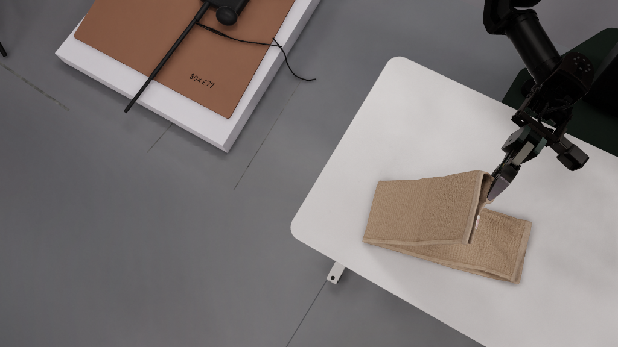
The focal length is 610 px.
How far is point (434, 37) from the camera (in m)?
2.576
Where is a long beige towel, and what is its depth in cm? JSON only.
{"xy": [468, 242], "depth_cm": 122.4}
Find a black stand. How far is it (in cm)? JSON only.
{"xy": [230, 15], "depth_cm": 249.4}
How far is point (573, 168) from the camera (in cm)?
130.8
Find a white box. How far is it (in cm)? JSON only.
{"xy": [225, 130], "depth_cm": 244.4}
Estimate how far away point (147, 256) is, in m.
2.428
